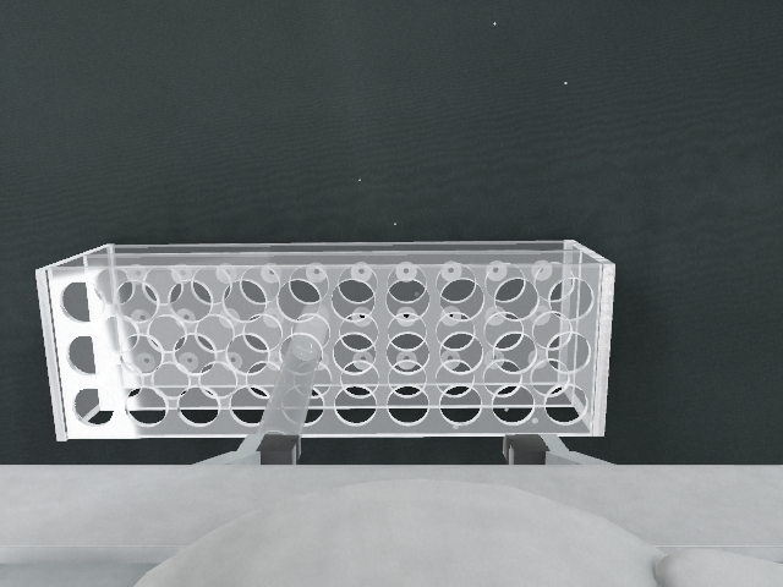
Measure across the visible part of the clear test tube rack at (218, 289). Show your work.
True size ~ 25.3 cm
Edges: (44, 343), (610, 337)
Apparent size = sqrt((610 - 44)**2 + (343 - 337)**2) = 566 px
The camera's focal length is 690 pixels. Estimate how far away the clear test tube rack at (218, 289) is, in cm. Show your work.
Depth = focal length * true size / apparent size = 690 * 25.3 / 566 = 30.8 cm
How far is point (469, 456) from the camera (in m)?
0.400
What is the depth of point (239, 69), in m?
0.353
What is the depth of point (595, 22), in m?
0.347
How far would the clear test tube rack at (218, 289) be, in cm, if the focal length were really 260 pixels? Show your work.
Depth = focal length * true size / apparent size = 260 * 25.3 / 566 = 11.6 cm
